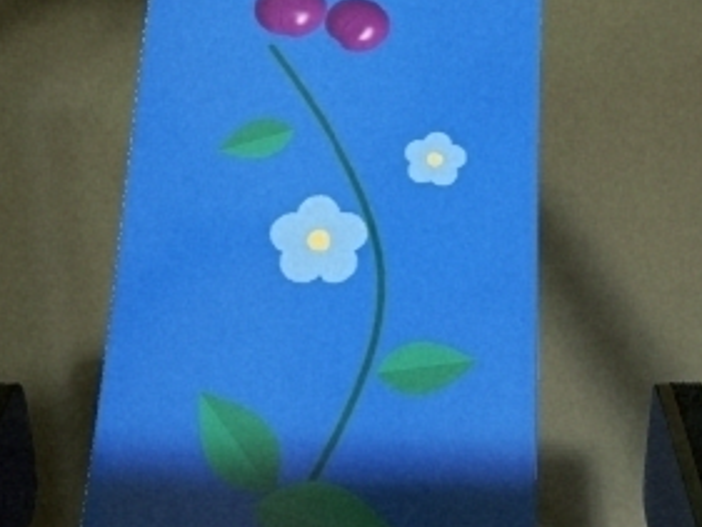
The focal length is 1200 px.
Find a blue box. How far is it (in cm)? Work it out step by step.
Position in the image: (370, 258)
Opposite edges: (127, 172), (536, 178)
Apparent size = sqrt((536 - 127)^2 + (178 - 172)^2) = 409 px
Actual size: about 5.5 cm
Distance from the camera = focal length * actual size / apparent size = 1200 * 5.5 / 409 = 16.1 cm
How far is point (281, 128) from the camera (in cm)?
16.3
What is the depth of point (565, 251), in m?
0.329
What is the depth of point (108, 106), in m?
0.347
